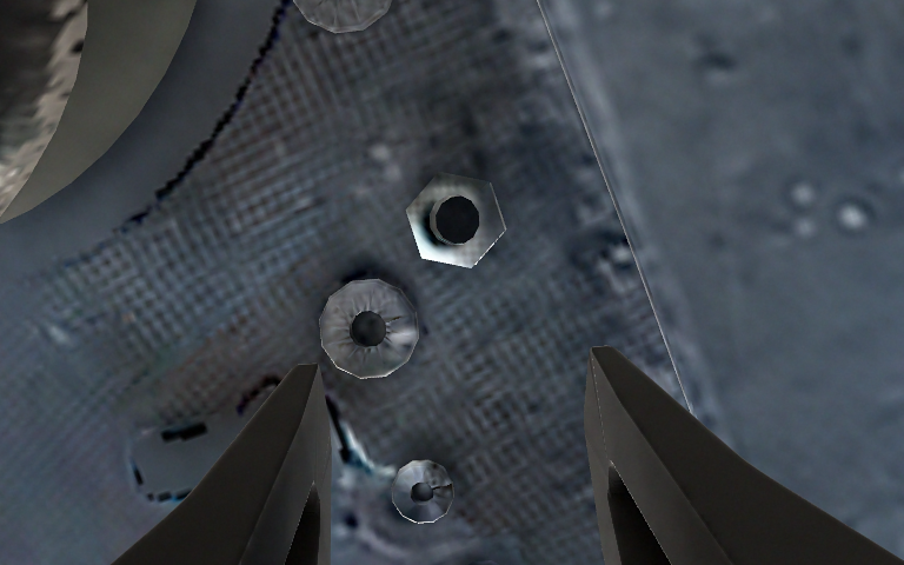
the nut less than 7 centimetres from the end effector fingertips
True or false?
true
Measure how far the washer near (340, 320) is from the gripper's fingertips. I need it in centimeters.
about 5.6 centimetres
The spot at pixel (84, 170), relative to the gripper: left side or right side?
left
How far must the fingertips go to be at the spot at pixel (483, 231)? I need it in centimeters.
about 4.7 centimetres
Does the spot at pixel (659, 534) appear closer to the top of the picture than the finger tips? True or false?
false
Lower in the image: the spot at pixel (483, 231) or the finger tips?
the finger tips
